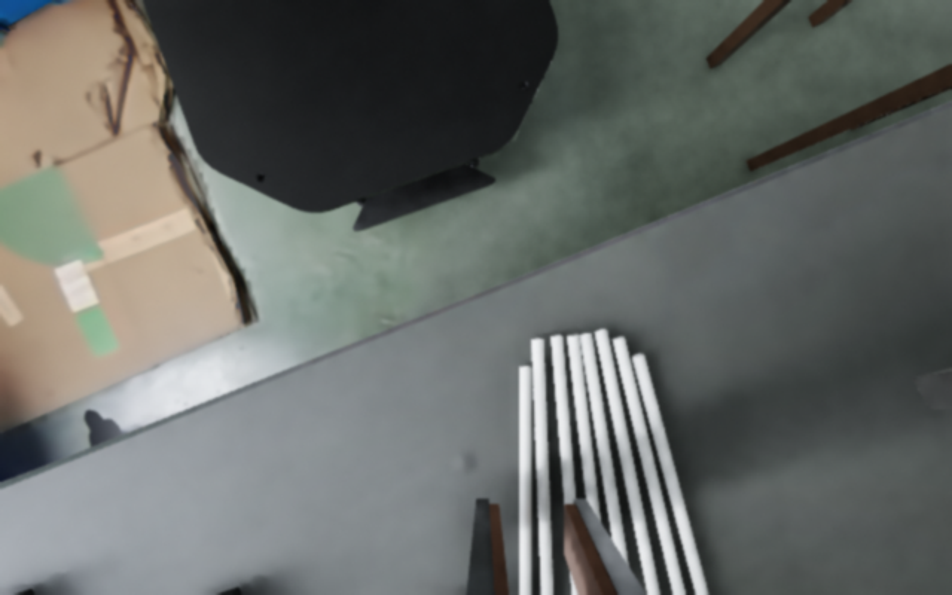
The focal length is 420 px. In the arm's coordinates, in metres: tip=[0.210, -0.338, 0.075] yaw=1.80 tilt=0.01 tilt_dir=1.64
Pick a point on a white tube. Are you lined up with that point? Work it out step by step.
White tube: at (647, 397)
Spot straight below the gripper: (528, 516)
Offset right in the image ≈ 0.036 m
Offset up in the image ≈ 0.037 m
Image right, in the arm's axes = (cos(yaw), sin(yaw)) = (cos(1.80), sin(1.80)) = (-0.227, 0.974)
Image up, in the arm's axes = (-sin(yaw), cos(yaw)) = (-0.974, -0.227)
Move = offset right * image right + offset up * image up = 0.036 * (-0.227, 0.974) + 0.037 * (-0.974, -0.227) = (-0.044, 0.027) m
Target = tip + move = (0.210, -0.338) + (-0.044, 0.027) = (0.166, -0.311) m
Distance to move = sqrt((-0.044)^2 + 0.027^2) = 0.052 m
Lined up (within 0.02 m)? 0.052 >= 0.02, so no
